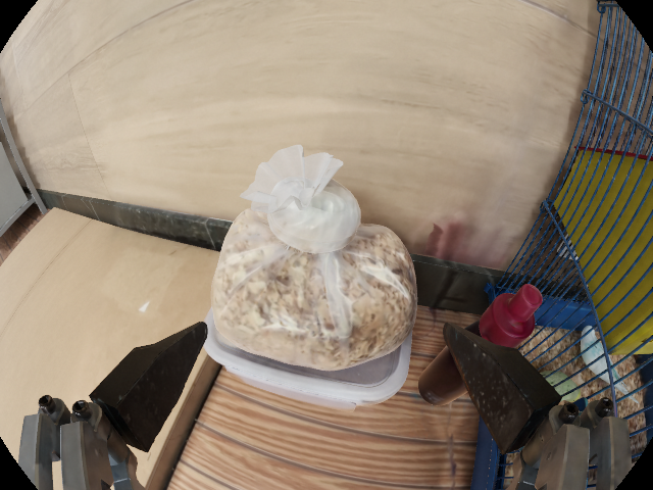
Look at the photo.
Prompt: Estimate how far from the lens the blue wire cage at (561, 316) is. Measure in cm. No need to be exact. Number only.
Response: 34

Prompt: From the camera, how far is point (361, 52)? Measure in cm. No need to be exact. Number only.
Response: 22

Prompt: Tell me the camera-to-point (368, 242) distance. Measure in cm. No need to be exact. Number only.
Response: 26

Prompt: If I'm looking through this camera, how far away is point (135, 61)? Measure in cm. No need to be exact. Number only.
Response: 26

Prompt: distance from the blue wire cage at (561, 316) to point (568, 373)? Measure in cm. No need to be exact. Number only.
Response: 11

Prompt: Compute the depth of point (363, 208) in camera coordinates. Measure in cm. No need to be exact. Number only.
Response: 35

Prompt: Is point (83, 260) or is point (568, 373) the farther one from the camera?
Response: point (83, 260)

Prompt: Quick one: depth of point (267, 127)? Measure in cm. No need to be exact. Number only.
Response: 30

